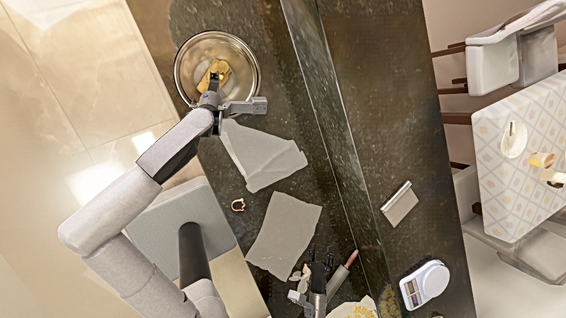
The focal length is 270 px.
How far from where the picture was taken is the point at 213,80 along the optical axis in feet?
2.57

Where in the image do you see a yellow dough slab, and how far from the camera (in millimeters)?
(212, 67), 911 millimeters

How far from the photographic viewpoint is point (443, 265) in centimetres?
113.3

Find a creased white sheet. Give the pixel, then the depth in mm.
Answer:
[274, 154], 1053 mm

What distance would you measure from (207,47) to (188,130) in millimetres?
411

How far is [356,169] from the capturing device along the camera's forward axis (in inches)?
38.74

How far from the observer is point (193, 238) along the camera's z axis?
4.560ft

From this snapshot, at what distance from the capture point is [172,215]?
1557 millimetres

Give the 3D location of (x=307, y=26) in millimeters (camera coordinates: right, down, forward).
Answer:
(78, -429, 891)

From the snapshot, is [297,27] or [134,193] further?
[297,27]

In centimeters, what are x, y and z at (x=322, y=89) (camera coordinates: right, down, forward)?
(13.9, -24.4, 96.8)

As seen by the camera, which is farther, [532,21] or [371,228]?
[532,21]

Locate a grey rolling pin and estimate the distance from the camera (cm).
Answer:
(336, 282), 122.1 cm

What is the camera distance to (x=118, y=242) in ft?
1.84

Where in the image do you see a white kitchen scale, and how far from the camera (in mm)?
(418,293), 1128 mm

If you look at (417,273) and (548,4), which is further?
(548,4)

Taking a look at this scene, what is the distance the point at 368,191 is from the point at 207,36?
73.2cm

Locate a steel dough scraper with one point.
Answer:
[405,199]

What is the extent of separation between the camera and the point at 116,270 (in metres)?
0.56

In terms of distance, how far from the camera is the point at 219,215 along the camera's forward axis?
1.66m

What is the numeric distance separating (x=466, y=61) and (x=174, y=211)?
2197 mm

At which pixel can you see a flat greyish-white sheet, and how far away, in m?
(283, 233), 1.135 m

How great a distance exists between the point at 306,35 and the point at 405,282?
101.4cm
